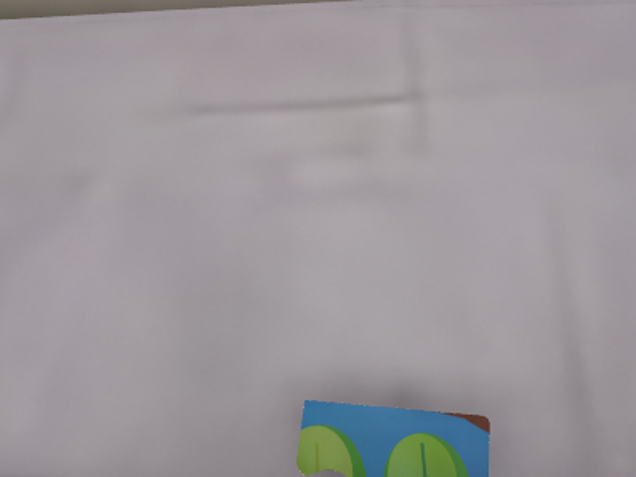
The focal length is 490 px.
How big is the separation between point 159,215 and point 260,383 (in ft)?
0.25

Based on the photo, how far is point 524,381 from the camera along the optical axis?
0.15 meters

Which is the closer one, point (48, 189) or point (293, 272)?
point (293, 272)

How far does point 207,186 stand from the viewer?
0.19m

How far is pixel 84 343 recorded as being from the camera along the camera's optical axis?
17.7 centimetres

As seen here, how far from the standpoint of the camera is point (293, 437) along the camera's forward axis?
152 millimetres

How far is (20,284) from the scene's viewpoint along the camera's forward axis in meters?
0.19

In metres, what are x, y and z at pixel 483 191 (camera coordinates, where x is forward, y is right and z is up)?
(0.174, 0.061, 0.017)

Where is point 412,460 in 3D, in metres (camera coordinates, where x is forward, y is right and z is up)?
(0.099, 0.020, -0.047)

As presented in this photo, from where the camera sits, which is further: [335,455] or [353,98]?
[353,98]

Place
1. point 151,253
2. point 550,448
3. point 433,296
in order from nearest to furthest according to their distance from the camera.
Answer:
point 550,448
point 433,296
point 151,253

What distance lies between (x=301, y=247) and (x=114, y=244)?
0.07 metres

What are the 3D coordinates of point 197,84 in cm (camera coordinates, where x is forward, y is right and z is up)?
(21.5, -4.7, 6.2)

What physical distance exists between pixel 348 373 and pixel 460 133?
0.10m

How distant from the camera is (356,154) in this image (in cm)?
18.9

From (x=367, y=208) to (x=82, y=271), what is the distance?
104 millimetres

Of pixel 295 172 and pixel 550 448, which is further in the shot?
pixel 295 172

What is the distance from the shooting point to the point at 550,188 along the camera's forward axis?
0.17m

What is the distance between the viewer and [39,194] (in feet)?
0.67

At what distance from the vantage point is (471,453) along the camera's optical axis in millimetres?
98

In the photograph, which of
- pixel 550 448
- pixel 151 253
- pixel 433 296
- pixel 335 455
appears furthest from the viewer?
pixel 151 253

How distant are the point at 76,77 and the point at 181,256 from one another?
0.10 meters

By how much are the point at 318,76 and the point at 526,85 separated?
84 mm
